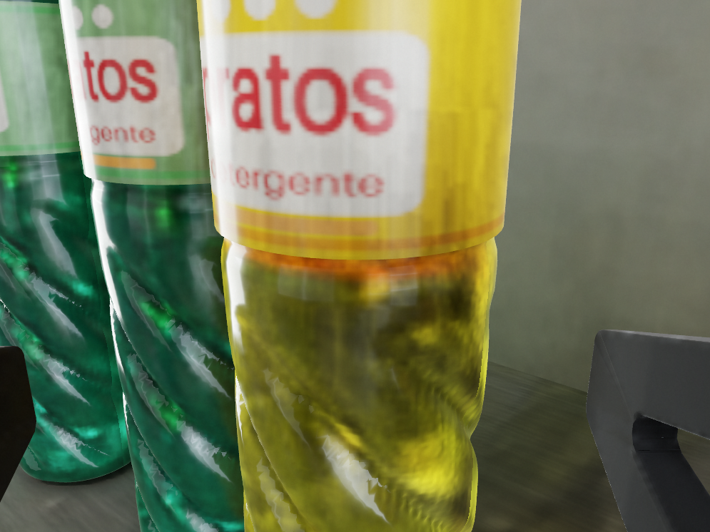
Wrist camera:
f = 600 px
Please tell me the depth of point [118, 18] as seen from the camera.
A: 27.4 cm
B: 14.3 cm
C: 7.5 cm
B: 14.3 cm
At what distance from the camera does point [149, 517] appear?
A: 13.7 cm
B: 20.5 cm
B: 20.5 cm
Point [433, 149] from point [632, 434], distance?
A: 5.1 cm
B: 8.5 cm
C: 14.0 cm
A: 5.1 cm
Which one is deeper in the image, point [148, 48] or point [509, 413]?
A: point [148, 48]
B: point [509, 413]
B: point [509, 413]
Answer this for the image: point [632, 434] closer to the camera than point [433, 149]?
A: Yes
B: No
A: Yes
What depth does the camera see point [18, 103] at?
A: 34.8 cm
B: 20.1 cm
B: 20.1 cm
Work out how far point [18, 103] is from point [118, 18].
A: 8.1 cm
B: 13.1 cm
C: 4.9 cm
A: 8.1 cm
